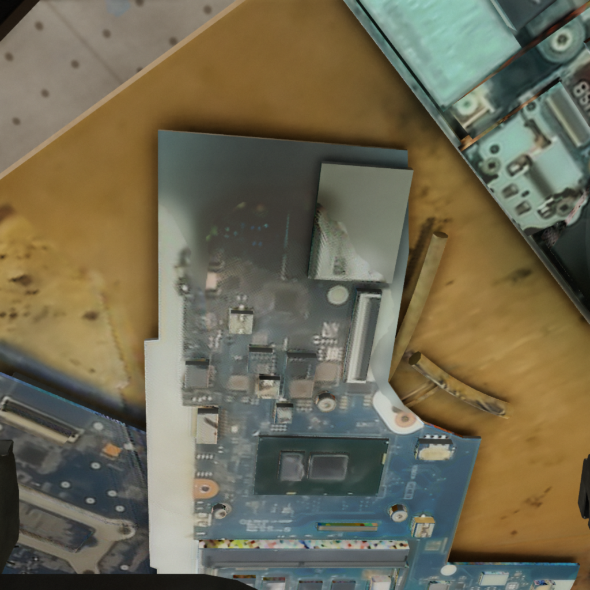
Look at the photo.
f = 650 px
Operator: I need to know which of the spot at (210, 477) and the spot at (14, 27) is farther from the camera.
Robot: the spot at (14, 27)
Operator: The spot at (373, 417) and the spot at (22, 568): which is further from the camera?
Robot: The more distant is the spot at (22, 568).
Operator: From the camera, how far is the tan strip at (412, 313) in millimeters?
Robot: Depth: 188 mm.
